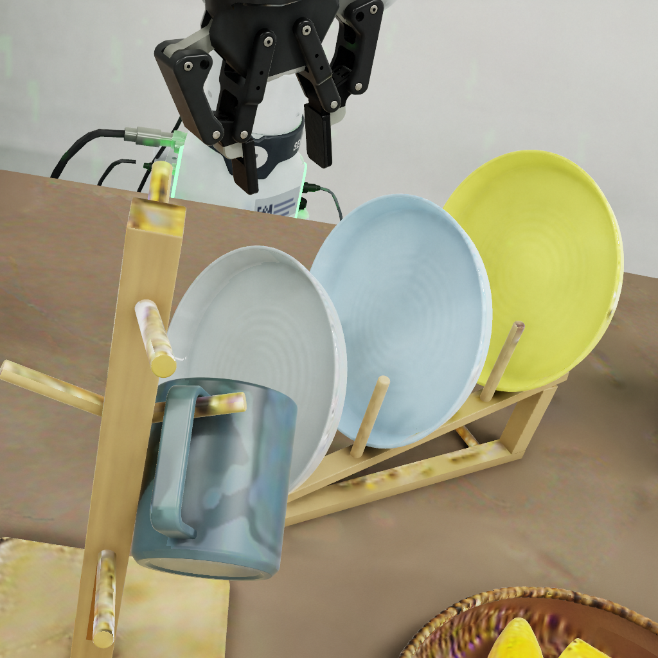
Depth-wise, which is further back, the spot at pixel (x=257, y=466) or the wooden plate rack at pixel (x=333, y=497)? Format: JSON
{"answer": "wooden plate rack at pixel (x=333, y=497)"}
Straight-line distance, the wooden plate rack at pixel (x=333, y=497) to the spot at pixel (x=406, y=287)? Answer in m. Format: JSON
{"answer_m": 0.167}
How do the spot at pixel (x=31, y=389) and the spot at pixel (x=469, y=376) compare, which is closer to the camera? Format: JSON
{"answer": "spot at pixel (x=31, y=389)"}
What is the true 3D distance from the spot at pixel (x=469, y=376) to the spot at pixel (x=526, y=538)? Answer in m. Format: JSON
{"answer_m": 0.190}
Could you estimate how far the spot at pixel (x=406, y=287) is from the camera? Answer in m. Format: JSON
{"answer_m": 0.830}
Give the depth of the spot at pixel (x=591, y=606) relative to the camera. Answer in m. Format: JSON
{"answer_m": 0.799}
